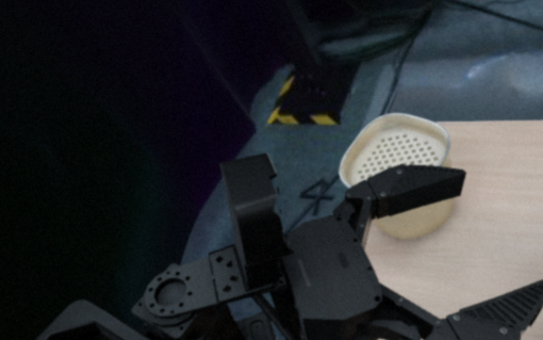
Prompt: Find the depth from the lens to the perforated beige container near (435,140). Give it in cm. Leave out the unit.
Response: 65.6

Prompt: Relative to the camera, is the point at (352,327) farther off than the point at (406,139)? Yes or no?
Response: no

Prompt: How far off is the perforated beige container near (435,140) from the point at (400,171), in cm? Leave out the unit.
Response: 32.3

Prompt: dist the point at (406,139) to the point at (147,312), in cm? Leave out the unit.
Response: 50.2

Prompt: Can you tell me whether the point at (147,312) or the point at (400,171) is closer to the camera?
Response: point at (147,312)

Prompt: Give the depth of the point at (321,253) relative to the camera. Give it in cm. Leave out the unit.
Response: 30.3

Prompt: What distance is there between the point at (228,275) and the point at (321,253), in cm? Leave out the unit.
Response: 6.3

